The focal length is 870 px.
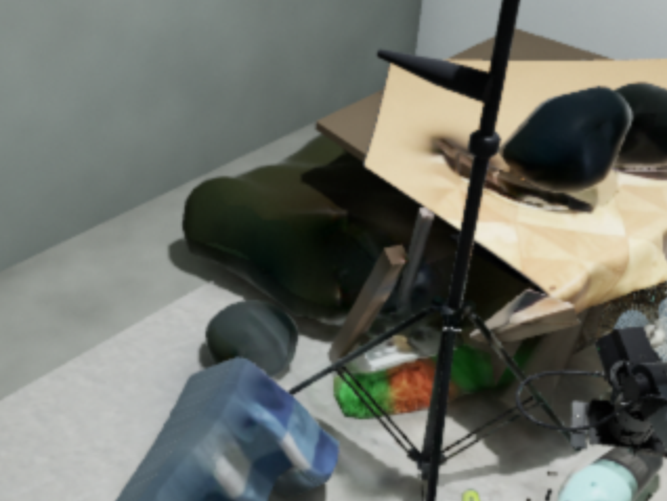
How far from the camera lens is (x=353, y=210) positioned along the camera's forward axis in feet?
6.479

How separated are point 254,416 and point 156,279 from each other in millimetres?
698

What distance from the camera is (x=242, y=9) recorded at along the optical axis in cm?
239.8

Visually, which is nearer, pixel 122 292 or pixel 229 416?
pixel 229 416

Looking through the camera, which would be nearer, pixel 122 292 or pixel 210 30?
pixel 122 292

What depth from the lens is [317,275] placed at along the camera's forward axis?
6.156 ft

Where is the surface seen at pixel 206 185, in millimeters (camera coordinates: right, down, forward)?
(-301, -154, 2046)

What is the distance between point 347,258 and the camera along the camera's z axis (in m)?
1.855

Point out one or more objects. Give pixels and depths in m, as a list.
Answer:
- blue bag (252, 434): 1.511 m
- mint handheld vacuum (596, 489): 1.566 m
- dark helmet (590, 131): 1.540 m
- black folding stand (479, 86): 1.185 m

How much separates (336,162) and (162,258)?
1.642ft

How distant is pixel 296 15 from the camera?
258.5 cm

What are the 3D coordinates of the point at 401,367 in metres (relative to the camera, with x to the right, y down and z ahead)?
(0.135, 0.241, 1.817)

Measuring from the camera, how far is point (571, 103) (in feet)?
5.133

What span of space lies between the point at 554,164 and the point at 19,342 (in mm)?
1182

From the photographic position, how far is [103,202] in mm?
2285

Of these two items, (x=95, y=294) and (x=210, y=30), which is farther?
(x=210, y=30)

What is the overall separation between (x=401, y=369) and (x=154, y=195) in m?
0.972

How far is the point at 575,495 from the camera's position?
1.571 meters
